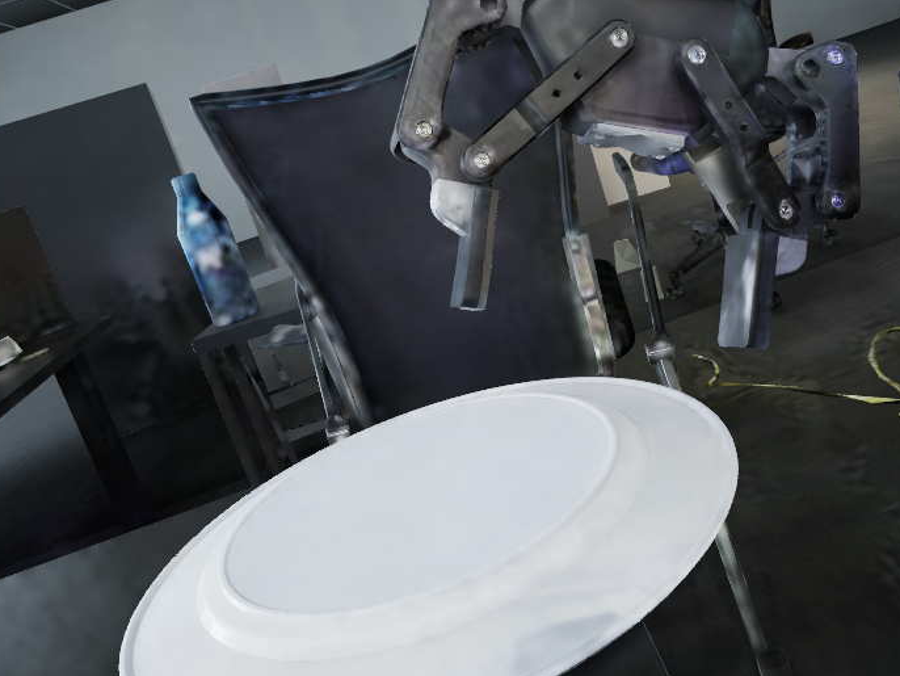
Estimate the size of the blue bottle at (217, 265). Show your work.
Real size ≈ 37.8 cm
Opposite edges: (181, 176), (240, 321)
Size in pixels = sqrt((240 - 181)^2 + (321 - 176)^2) = 157 px
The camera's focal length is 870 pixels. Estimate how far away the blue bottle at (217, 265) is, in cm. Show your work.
Depth = focal length * real size / size in pixels = 870 * 37.8 / 157 = 209.5 cm
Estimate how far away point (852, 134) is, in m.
0.283
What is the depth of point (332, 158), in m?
1.107
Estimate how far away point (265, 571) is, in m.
0.245
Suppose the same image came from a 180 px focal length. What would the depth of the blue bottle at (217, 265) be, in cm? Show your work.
Depth = focal length * real size / size in pixels = 180 * 37.8 / 157 = 43.3 cm
